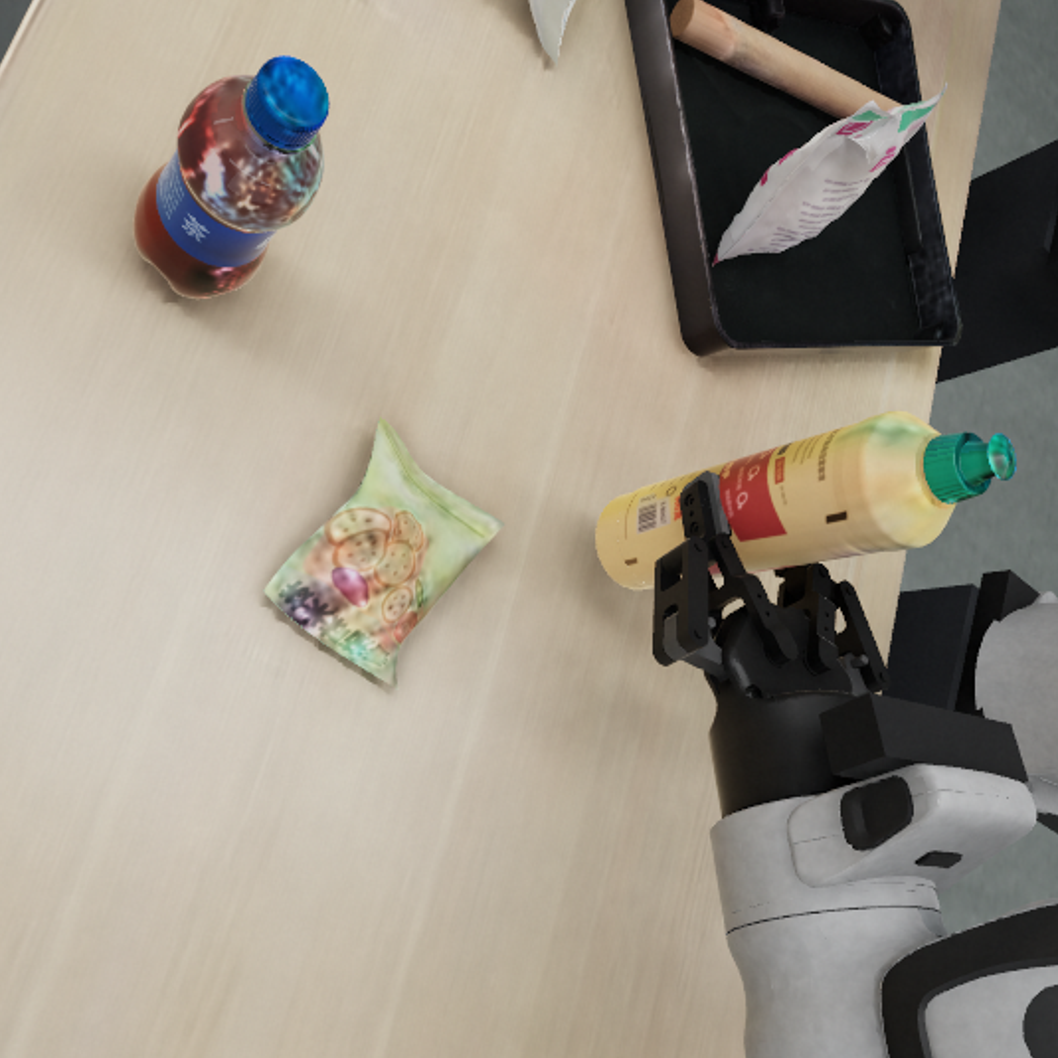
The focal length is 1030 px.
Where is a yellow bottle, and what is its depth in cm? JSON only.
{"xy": [855, 495], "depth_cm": 43.7}
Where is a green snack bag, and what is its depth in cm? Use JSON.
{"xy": [422, 532], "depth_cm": 56.3}
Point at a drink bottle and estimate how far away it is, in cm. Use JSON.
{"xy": [206, 194], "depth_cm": 43.0}
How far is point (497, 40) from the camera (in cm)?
65.2
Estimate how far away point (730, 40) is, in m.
0.724
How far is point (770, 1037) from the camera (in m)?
0.401
